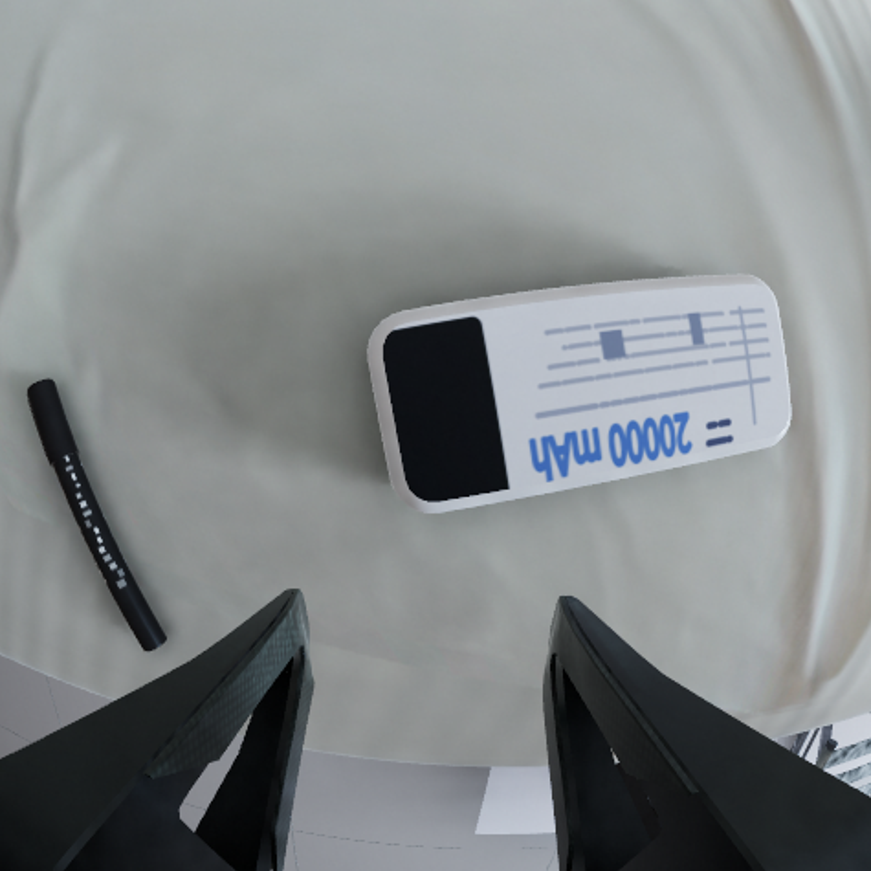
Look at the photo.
[INFO] 3D distance between the white rounded block at (461, 444) and the black marker at (132, 609): 17.0 cm.
[INFO] width of the white rounded block: 6.5 cm.
[INFO] depth to the black marker at (132, 609): 18.9 cm.
[INFO] the black marker cap distance from lens: 17.6 cm.
